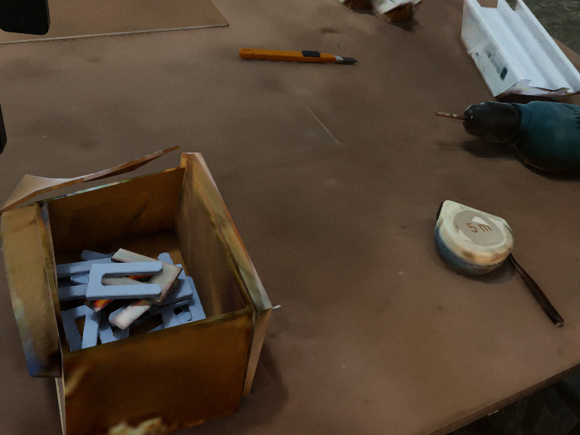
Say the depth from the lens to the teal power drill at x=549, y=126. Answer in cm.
62.8
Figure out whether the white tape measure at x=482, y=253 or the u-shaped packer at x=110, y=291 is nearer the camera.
u-shaped packer
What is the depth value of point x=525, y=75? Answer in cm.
71.2
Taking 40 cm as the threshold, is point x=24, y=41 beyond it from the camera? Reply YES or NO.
YES
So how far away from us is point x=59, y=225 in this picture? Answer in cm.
44.3
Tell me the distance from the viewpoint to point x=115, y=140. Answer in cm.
59.5
